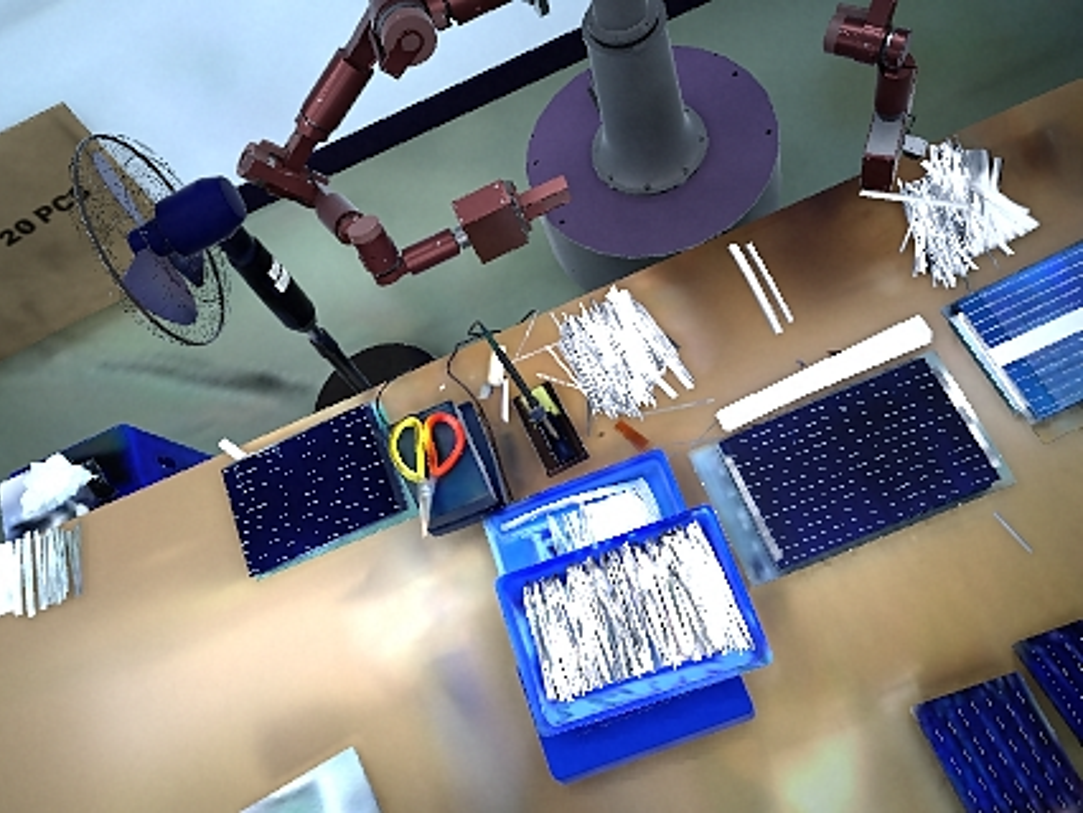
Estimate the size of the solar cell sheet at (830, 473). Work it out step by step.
Actual size ≈ 33.5 cm
Opposite edges: (750, 508), (968, 415)
Size in pixels = √((968 − 750)² + (508 − 415)²) = 237 px
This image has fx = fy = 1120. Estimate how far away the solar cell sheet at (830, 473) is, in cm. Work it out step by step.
Depth = focal length × actual size ÷ size in pixels = 1120 × 33.5 ÷ 237 = 158.3 cm
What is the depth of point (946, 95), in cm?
266.8
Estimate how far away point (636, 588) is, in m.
1.596
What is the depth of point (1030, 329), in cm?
164.4
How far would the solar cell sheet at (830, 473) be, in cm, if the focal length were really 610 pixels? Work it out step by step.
Depth = focal length × actual size ÷ size in pixels = 610 × 33.5 ÷ 237 = 86.2 cm
